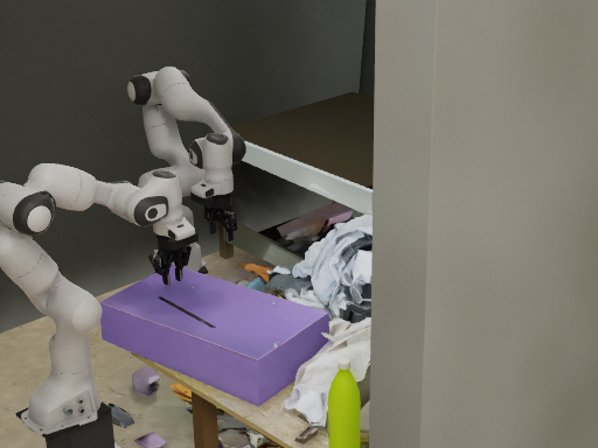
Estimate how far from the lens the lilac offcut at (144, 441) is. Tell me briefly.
Maybe 4.16 m.

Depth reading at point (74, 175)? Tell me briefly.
2.81 m from the camera.

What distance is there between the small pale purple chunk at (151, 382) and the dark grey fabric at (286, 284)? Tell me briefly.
Roughly 1.03 m in a straight line.

